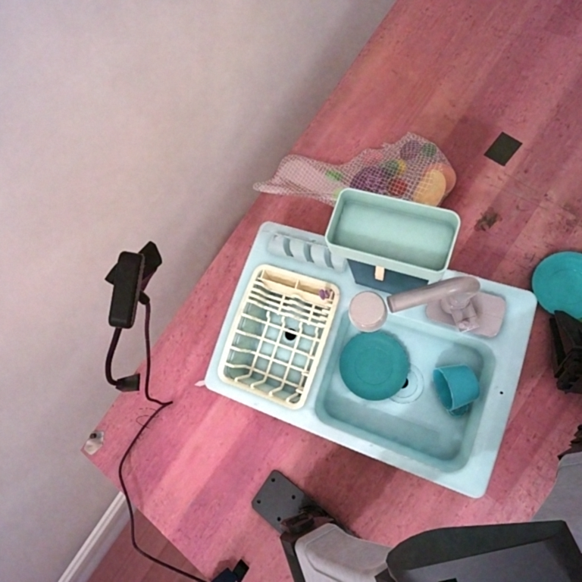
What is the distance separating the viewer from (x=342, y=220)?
0.407m

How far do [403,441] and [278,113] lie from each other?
26.50 inches

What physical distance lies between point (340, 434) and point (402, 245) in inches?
11.16

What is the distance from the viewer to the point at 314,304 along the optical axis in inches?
24.40

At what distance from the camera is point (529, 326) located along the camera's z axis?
20.35 inches

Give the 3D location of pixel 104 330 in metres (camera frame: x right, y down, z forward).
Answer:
(-0.355, 0.076, 0.784)

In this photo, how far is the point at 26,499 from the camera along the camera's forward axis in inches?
34.74

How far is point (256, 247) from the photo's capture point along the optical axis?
24.63 inches

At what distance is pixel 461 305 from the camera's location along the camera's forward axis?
1.584 feet

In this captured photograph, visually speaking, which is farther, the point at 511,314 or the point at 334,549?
the point at 511,314

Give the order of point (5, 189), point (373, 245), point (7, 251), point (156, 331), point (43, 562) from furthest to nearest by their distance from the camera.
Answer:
1. point (43, 562)
2. point (156, 331)
3. point (7, 251)
4. point (5, 189)
5. point (373, 245)

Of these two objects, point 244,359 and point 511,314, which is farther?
point 244,359

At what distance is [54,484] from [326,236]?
941 millimetres

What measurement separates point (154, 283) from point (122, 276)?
15.94 inches

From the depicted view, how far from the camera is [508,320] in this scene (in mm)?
524

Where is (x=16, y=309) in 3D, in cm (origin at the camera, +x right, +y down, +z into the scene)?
(-39.5, 2.7, 59.2)

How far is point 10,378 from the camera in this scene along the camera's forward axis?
25.83 inches
